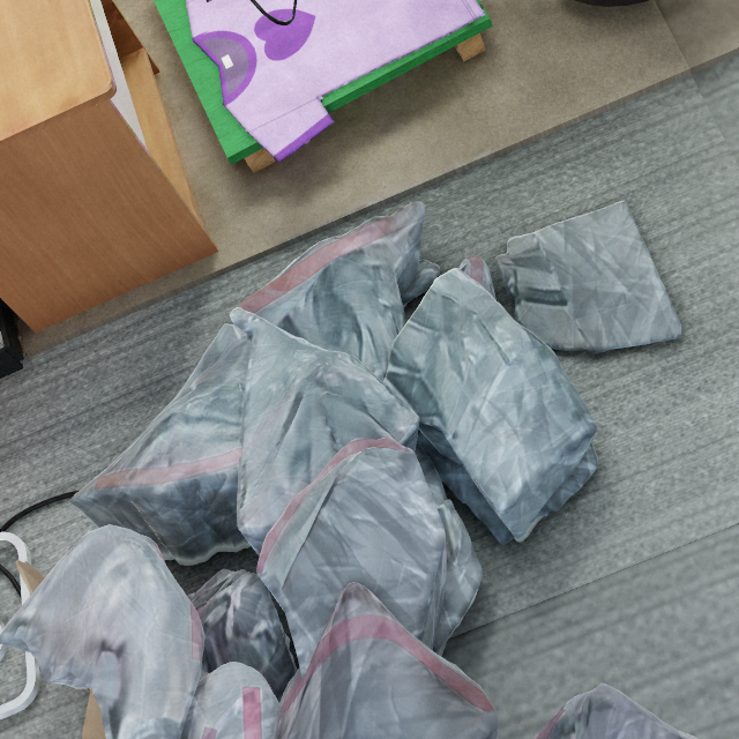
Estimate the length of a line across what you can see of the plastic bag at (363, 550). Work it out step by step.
Real size ≈ 24.3 cm
Opposite edges: (258, 575), (444, 532)
Size in pixels = √((444 - 258)² + (575 - 532)²) = 191 px
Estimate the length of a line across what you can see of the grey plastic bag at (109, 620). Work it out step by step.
Real size ≈ 24.5 cm
Opposite edges: (52, 570), (193, 696)
Size in pixels = √((193 - 52)² + (696 - 570)²) = 189 px
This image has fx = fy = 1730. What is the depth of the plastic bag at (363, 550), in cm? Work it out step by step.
Depth = focal length × real size / size in pixels = 1730 × 24.3 / 191 = 220.1 cm
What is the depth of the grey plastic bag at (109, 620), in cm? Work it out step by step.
Depth = focal length × real size / size in pixels = 1730 × 24.5 / 189 = 224.3 cm
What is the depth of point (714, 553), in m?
2.30
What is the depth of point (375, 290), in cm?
250.4
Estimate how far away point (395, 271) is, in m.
2.54
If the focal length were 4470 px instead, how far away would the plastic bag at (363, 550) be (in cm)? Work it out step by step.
Depth = focal length × real size / size in pixels = 4470 × 24.3 / 191 = 568.7 cm
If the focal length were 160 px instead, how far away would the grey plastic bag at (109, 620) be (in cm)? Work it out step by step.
Depth = focal length × real size / size in pixels = 160 × 24.5 / 189 = 20.7 cm
